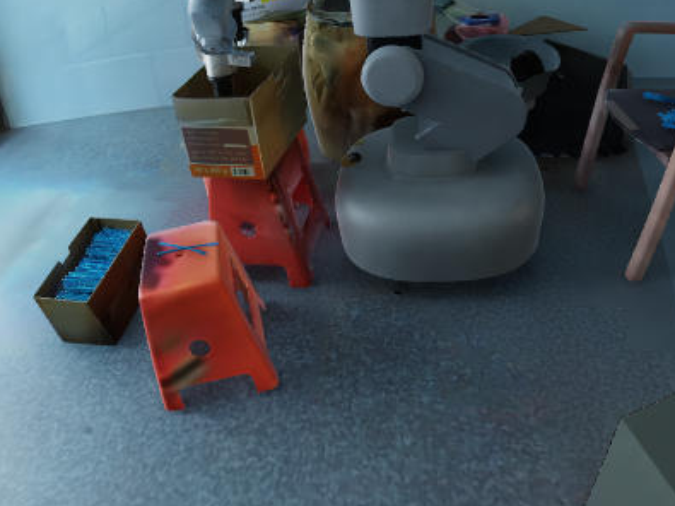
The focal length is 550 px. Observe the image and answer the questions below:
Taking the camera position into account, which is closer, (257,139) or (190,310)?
(190,310)

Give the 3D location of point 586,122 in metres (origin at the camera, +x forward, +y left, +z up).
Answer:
(1.887, -0.934, 0.492)

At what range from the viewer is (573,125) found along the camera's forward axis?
1898mm

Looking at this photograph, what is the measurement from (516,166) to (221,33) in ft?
2.666

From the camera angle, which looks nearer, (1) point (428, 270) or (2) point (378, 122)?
(1) point (428, 270)

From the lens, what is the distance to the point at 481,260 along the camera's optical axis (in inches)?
51.32

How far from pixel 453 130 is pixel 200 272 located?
2.212 ft

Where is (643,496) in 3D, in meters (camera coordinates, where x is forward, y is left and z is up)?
(0.660, -0.419, -0.369)

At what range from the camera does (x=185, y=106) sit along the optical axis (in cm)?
123.1

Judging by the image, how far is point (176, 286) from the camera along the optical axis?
1092 mm

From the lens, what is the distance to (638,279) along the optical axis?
134.0 cm

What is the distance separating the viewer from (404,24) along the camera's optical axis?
1155 millimetres

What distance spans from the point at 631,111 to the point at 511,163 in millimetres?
375

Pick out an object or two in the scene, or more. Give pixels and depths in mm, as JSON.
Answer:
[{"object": "brown cardboard box", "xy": [120, 294], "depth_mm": 1454}, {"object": "orange stool", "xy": [183, 306], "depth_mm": 1106}, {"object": "closed box", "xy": [657, 482], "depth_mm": 618}, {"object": "armchair", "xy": [609, 100], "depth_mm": 1388}]

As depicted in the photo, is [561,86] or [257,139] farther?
[561,86]

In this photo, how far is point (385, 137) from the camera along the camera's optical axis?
62.16 inches

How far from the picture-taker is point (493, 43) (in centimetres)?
199.1

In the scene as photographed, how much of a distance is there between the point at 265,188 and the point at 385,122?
2.249 feet
